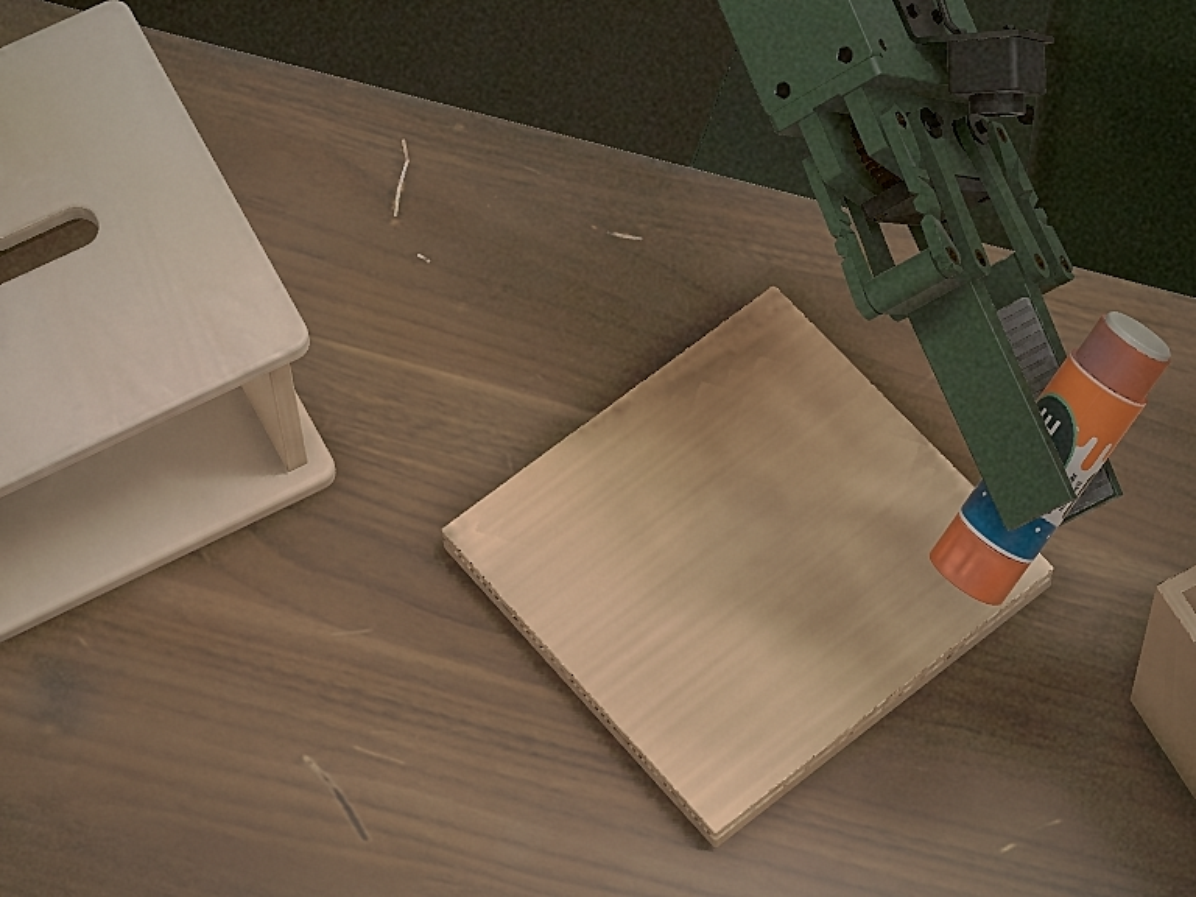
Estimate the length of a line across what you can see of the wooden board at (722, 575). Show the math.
Actual size ≈ 15.4 cm
Edges: (574, 692), (913, 425)
Size in the image = √((913 - 574)² + (692 - 425)²) = 432 px
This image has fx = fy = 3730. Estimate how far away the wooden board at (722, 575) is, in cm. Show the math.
Distance from the camera = focal length × actual size / size in the image = 3730 × 15.4 / 432 = 133.0 cm
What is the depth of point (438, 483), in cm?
131.2
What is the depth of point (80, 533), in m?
1.295
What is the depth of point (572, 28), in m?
2.449
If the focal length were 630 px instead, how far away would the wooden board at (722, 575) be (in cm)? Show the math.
Distance from the camera = focal length × actual size / size in the image = 630 × 15.4 / 432 = 22.5 cm
